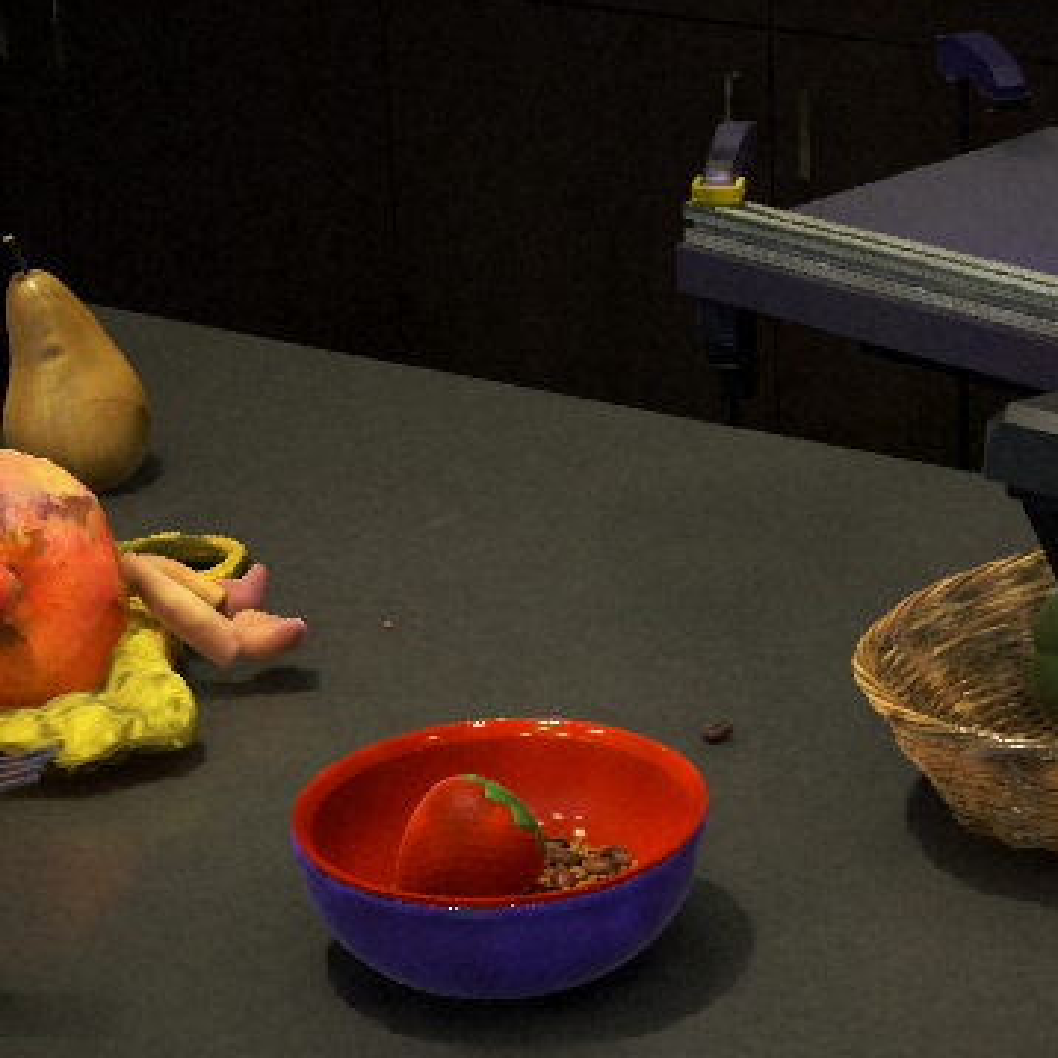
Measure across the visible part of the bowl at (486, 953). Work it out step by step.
True size ≈ 11.6 cm
Edge pixels: (322, 917), (685, 897)
Size in the image = √((685 - 322)² + (917 - 897)²) = 364 px
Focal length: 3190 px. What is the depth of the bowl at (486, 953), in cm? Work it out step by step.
Distance from the camera = focal length × true size / size in the image = 3190 × 11.6 / 364 = 101.7 cm
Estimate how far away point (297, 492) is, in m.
1.46
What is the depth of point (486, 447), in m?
1.52
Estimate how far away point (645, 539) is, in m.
1.41
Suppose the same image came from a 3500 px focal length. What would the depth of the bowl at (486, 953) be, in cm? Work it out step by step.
Distance from the camera = focal length × true size / size in the image = 3500 × 11.6 / 364 = 111.5 cm
